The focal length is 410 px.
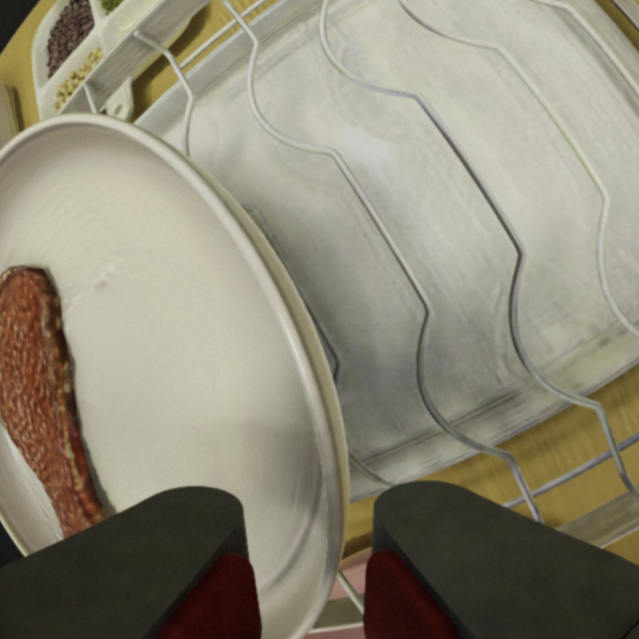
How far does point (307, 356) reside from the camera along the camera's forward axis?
0.256ft

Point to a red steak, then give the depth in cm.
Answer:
[24, 400], 15.2 cm

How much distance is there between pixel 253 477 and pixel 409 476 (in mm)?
84

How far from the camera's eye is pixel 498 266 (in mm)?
164

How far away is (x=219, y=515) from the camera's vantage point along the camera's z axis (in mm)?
63

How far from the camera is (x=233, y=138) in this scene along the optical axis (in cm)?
19.7

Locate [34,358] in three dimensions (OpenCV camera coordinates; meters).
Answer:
(-0.121, 0.019, 0.145)

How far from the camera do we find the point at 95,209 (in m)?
0.13

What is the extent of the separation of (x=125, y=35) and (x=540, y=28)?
0.19 m

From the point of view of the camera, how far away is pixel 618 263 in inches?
5.73

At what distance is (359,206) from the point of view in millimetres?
181

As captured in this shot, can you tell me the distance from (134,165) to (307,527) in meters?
0.13

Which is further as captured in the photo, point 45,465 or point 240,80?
point 240,80

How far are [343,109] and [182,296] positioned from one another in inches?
4.74

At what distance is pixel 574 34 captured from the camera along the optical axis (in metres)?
0.13

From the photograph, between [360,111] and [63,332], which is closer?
[63,332]

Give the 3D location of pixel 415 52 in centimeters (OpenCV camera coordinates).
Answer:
(4.6, -12.5, 16.1)

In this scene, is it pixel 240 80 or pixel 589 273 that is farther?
pixel 240 80
